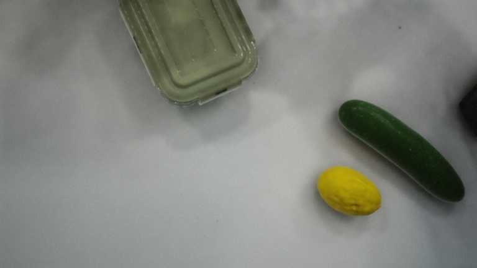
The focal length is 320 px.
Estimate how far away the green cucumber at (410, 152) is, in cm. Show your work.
Physical span ≈ 16.5 cm
Edge pixels: (344, 102), (465, 194)
Span in pixels = √((465 - 344)² + (194 - 102)²) = 152 px
Distance = focal length × physical span / span in pixels = 320 × 16.5 / 152 = 34.7 cm
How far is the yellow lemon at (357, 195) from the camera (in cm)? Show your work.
Physical span ≈ 6.7 cm
Edge pixels: (319, 176), (379, 207)
Span in pixels = √((379 - 319)² + (207 - 176)²) = 68 px
Distance = focal length × physical span / span in pixels = 320 × 6.7 / 68 = 31.5 cm
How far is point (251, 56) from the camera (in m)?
0.31
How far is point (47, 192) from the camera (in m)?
0.34
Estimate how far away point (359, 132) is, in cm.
34.9
